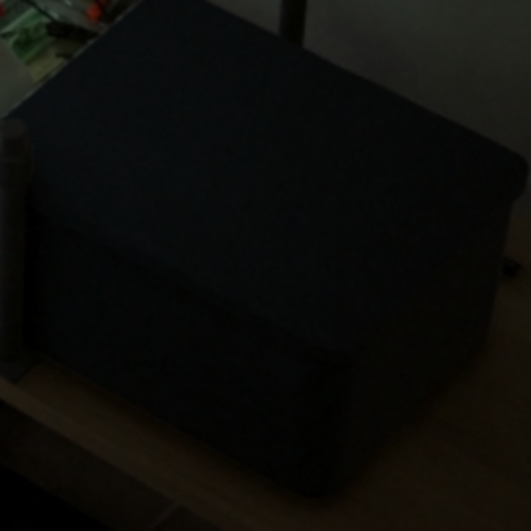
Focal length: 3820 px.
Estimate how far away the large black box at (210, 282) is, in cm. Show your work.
True span ≈ 45.1 cm
Edges: (147, 413), (321, 57)
Apparent span = √((321 - 147)² + (413 - 57)²) = 396 px
Depth = focal length · true span / apparent span = 3820 · 45.1 / 396 = 435.1 cm
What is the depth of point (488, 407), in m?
4.283
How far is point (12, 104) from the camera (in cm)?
454.2
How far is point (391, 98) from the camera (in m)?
4.285
